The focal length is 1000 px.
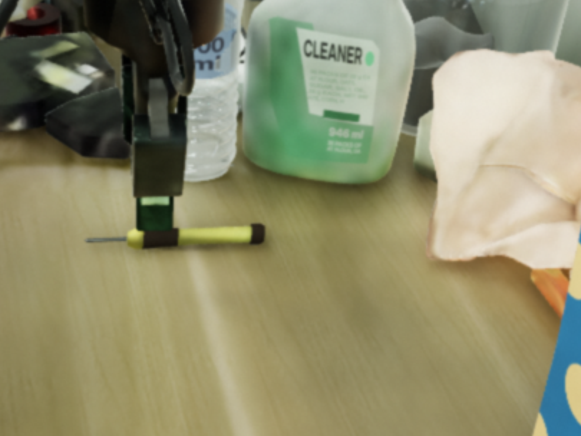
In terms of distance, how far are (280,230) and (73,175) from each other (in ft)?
0.507

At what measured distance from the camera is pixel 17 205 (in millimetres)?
677

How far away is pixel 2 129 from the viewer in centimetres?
74.5

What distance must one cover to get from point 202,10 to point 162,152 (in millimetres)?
75

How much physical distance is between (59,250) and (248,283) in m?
0.123

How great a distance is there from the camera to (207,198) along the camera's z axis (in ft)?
2.296

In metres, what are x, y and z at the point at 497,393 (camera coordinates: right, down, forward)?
(0.117, 0.100, 0.567)

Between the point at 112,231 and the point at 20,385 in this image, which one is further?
the point at 112,231

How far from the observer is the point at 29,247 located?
0.642 meters

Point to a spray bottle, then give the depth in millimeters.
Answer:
(301, 40), 665 millimeters

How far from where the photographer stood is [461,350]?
1.948ft

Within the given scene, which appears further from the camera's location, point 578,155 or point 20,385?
point 578,155

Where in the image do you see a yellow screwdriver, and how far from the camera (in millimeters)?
(158, 237), 646 millimeters

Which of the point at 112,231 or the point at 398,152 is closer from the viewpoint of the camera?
the point at 112,231

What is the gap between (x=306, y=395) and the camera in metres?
0.556

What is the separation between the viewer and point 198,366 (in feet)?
1.862

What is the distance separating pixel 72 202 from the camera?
2.244ft

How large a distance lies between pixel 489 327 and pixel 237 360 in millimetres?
158

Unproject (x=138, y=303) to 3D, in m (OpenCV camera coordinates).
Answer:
(-0.092, 0.051, 0.607)
